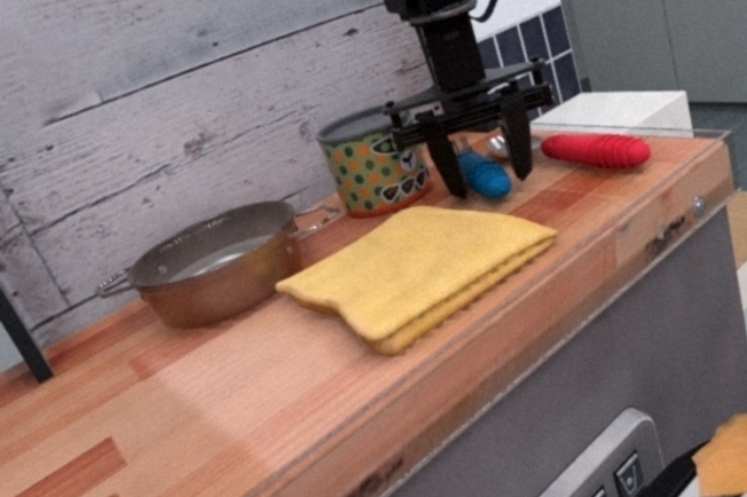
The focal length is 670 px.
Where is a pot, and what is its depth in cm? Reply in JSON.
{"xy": [230, 247], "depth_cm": 45.2}
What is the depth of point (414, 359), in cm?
28.6
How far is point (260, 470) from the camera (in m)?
0.249
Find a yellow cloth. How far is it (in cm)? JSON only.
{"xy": [468, 253], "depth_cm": 33.4}
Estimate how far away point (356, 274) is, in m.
0.348
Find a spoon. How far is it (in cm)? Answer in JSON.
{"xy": [628, 150], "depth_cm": 39.0}
